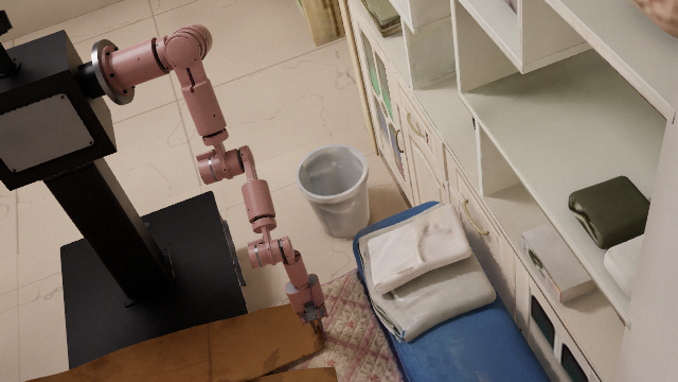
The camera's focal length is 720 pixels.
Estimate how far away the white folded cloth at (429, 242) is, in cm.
180.7
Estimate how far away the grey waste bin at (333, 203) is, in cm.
274.1
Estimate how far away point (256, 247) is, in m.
1.717
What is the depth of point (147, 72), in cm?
175.9
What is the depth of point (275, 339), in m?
1.987
